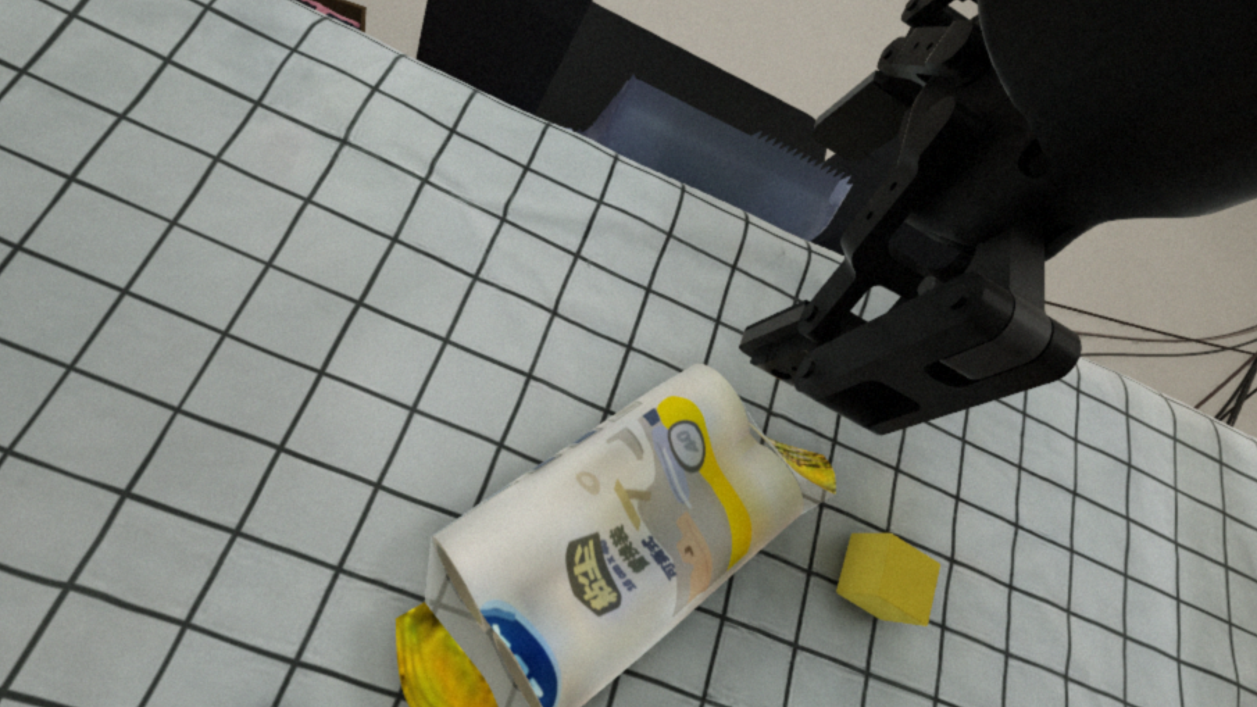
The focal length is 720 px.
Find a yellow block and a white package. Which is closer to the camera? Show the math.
Yellow block: at (909, 589), depth: about 38.2 cm
White package: at (585, 600), depth: about 31.3 cm
Depths: 31.3 < 38.2
Closer to the camera: white package
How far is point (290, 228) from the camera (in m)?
0.366
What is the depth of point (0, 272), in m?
0.316
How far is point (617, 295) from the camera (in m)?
0.419
